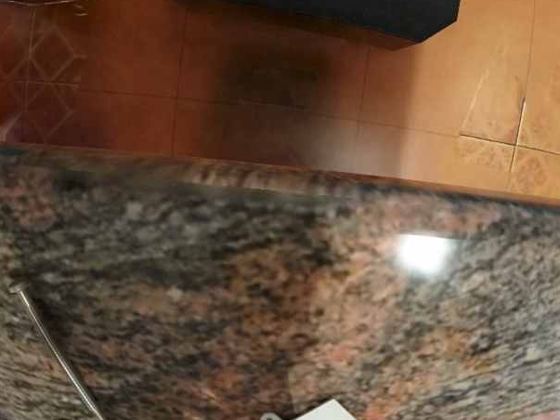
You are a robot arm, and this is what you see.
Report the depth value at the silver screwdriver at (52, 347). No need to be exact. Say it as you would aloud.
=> fifteen centimetres
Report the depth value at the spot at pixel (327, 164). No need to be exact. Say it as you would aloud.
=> one hundred two centimetres
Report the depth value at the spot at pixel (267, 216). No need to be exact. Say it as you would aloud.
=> fourteen centimetres
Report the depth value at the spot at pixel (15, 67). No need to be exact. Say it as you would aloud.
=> ninety-five centimetres
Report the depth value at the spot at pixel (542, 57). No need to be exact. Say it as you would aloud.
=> ninety-three centimetres
